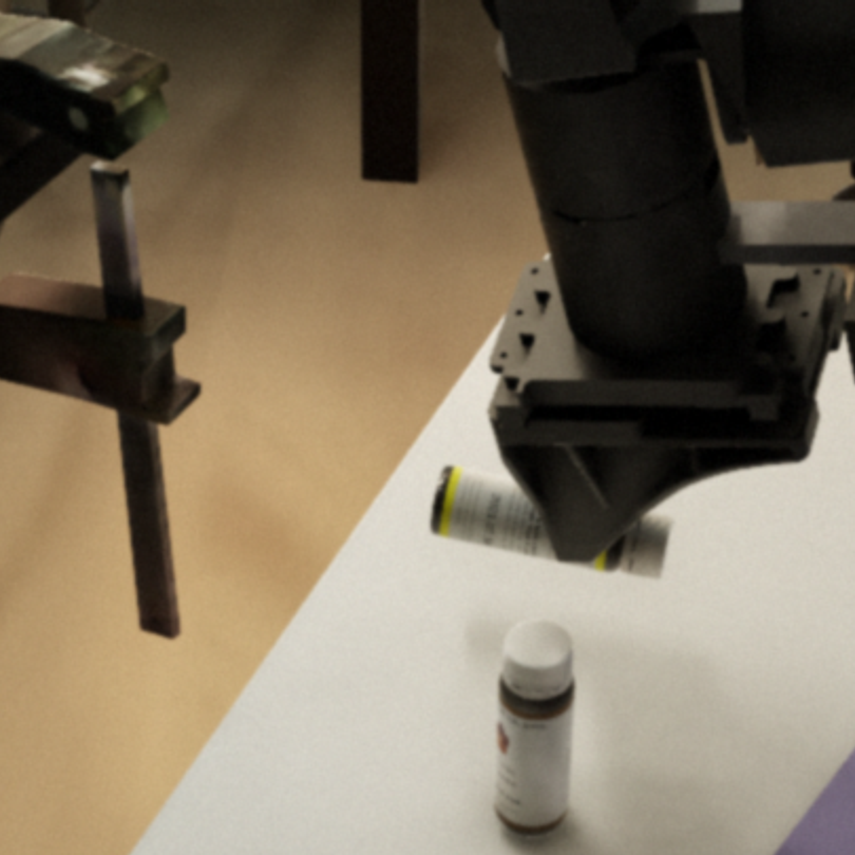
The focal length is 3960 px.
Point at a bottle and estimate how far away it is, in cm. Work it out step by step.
Position in the image: (539, 796)
Endpoints: (496, 752), (572, 756)
Span in the image = sqrt((572 - 496)^2 + (756 - 752)^2) = 76 px
Real span: about 2.4 cm
Depth = focal length * real span / span in the image = 3960 * 2.4 / 76 = 125.1 cm
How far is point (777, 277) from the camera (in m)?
1.219
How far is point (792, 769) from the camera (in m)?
1.282
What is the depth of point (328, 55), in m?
2.739
